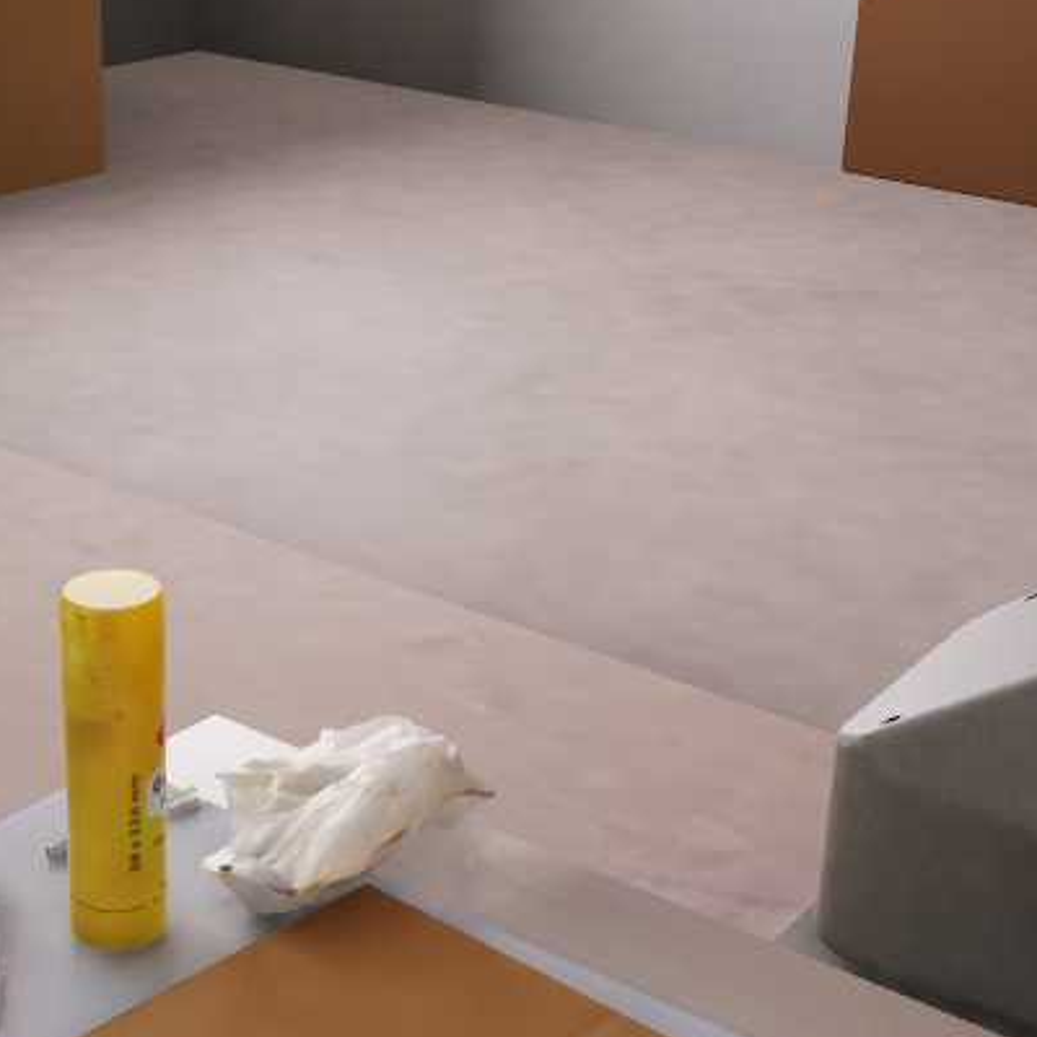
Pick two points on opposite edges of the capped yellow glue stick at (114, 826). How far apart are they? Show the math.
True span: about 2.9 cm
Edge pixels: (67, 828), (165, 824)
Apparent span = sqrt((165 - 67)^2 + (828 - 824)^2) = 98 px
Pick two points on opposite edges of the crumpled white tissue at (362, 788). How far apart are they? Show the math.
True span: about 8.5 cm
Edge pixels: (204, 868), (453, 744)
Apparent span = sqrt((453 - 204)^2 + (868 - 744)^2) = 278 px
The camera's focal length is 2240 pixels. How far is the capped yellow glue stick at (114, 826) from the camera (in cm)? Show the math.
Depth = focal length * true span / apparent span = 2240 * 2.9 / 98 = 66.3 cm
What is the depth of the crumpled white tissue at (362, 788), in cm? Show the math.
Depth = focal length * true span / apparent span = 2240 * 8.5 / 278 = 68.5 cm
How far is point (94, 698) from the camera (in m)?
0.635
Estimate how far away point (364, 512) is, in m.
2.275
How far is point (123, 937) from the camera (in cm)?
66.6
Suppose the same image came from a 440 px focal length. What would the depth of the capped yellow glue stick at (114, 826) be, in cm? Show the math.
Depth = focal length * true span / apparent span = 440 * 2.9 / 98 = 13.0 cm
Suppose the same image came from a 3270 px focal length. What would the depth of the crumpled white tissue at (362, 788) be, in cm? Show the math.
Depth = focal length * true span / apparent span = 3270 * 8.5 / 278 = 100.0 cm
